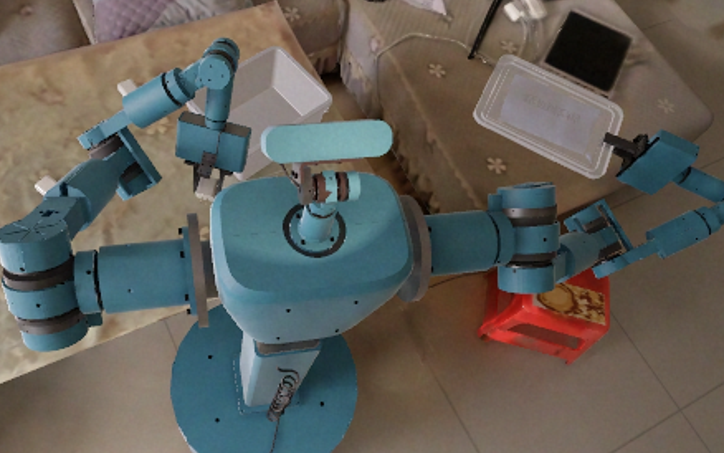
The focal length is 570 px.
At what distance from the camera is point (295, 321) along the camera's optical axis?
848mm

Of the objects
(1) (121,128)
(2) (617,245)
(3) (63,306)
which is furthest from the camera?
(2) (617,245)

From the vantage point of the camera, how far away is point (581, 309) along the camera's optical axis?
2.00 m

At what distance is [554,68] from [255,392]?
168.5 cm

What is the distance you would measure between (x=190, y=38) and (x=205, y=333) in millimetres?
852

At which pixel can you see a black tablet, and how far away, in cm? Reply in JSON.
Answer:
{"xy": [572, 57], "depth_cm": 235.5}

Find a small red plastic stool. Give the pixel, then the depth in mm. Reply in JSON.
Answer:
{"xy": [572, 305], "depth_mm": 2007}

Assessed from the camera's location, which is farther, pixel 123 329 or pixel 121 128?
pixel 123 329

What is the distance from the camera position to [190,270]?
0.78 meters

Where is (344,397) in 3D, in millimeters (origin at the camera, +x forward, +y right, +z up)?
(1674, -53, -512)

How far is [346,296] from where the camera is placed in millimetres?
793

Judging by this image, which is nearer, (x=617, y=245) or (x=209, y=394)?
(x=617, y=245)

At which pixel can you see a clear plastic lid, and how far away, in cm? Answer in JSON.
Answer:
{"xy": [551, 118], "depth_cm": 132.6}

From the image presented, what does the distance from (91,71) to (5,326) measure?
70.8 cm

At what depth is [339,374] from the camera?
1704mm

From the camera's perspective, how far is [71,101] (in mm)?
1402

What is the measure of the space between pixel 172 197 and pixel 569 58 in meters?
1.71

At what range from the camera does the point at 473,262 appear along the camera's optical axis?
3.079 ft

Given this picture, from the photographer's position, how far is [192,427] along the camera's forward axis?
153.4 cm

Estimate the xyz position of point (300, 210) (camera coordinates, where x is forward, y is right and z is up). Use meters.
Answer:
(0.815, -0.090, 0.022)
